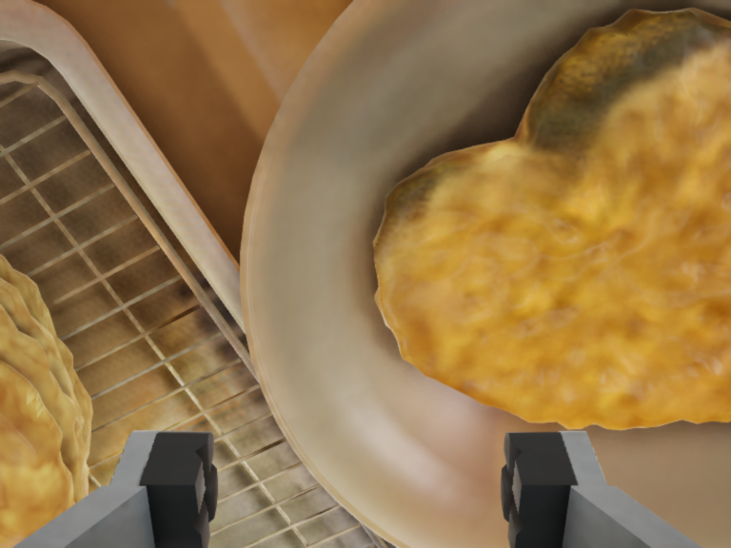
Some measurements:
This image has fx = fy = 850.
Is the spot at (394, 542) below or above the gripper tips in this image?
Below
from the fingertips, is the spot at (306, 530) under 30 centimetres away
Yes
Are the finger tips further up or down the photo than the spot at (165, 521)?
Up
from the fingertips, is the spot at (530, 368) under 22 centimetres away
Yes
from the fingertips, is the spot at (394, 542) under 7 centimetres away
No
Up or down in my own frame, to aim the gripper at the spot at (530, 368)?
Down
